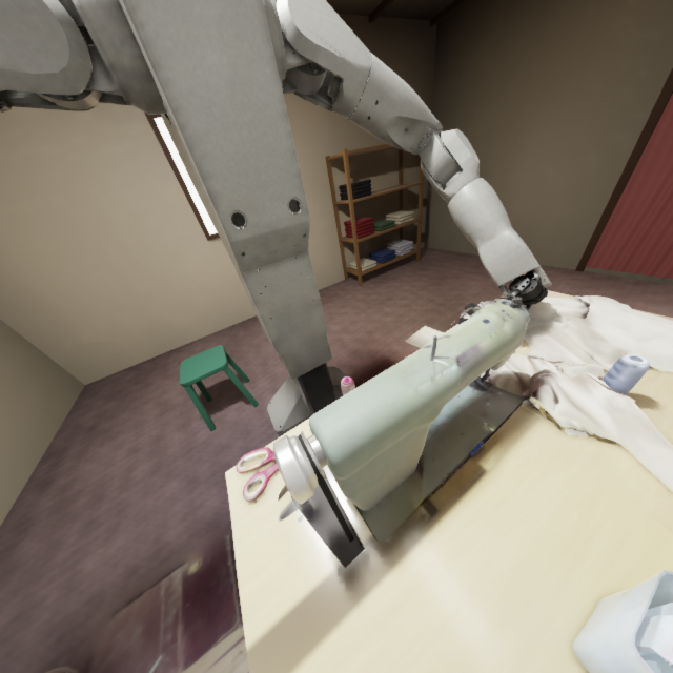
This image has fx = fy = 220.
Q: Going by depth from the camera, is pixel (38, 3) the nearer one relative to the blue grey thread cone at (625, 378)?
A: yes
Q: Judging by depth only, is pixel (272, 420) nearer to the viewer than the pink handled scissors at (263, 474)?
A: no
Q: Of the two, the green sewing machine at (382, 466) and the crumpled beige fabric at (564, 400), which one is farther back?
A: crumpled beige fabric
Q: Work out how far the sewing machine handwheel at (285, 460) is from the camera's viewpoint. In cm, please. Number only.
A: 26.7
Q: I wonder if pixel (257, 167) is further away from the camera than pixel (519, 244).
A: no
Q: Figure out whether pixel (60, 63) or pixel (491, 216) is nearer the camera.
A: pixel (60, 63)
